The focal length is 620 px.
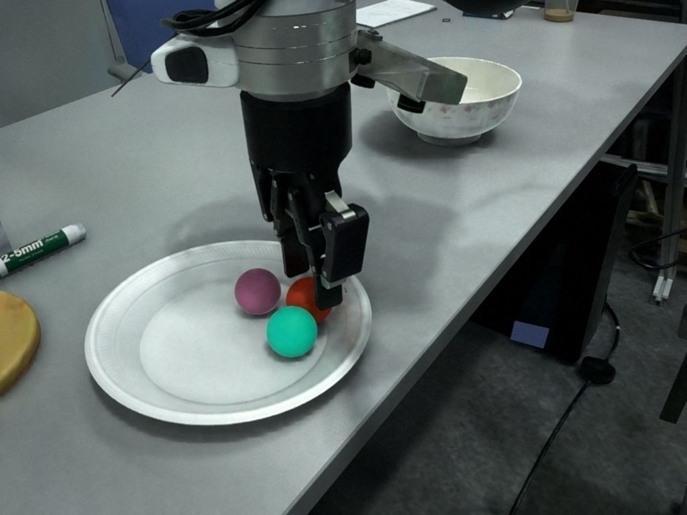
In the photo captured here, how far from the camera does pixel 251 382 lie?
47.1 centimetres

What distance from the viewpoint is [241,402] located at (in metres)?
0.451

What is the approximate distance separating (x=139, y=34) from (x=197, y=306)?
1.074m

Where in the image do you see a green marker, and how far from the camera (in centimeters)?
[49, 243], 62.8 centimeters

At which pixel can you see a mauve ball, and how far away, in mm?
[252, 287], 512 mm

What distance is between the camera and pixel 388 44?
1.542 ft

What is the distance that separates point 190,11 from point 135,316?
0.250 metres

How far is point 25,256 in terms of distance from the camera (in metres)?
0.612

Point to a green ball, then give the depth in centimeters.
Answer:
(296, 336), 46.8 centimeters

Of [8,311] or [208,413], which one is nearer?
[208,413]

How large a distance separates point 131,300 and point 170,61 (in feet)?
0.736

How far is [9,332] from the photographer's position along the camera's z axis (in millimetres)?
514

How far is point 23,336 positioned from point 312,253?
25.7 centimetres

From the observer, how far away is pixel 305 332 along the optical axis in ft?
1.546

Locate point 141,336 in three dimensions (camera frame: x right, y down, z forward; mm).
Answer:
(-169, 66, 515)

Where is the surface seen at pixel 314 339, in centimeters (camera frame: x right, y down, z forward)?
(-2.3, 6.4, 48.1)

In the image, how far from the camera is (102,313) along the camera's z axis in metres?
0.505

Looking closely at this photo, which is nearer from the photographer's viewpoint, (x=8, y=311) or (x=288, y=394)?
(x=288, y=394)

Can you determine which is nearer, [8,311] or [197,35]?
[197,35]

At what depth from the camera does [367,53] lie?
0.390 m
